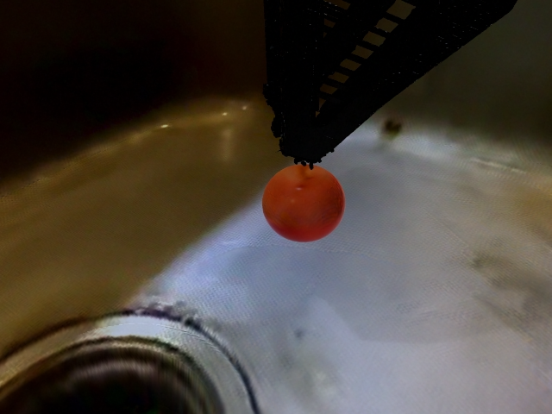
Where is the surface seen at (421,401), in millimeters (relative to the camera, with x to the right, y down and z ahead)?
(47, 62, 128)

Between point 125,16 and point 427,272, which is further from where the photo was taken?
point 125,16

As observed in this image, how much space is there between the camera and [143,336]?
0.523 feet

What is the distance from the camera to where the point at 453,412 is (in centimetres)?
12.3

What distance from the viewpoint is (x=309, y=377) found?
0.14 meters

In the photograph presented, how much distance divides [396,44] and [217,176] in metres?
0.16

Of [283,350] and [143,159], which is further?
[143,159]

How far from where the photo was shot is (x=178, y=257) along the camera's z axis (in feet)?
0.64

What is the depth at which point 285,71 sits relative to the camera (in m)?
0.12

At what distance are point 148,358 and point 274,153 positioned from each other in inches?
6.55

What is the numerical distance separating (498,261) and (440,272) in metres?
0.03

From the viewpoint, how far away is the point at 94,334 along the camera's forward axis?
0.16 metres

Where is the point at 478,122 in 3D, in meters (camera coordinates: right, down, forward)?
(0.126, -0.052, 0.248)

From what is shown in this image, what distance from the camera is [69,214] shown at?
0.23 meters

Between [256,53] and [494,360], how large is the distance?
26.6cm

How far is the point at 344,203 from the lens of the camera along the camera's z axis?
187 mm

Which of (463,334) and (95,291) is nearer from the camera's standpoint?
(463,334)
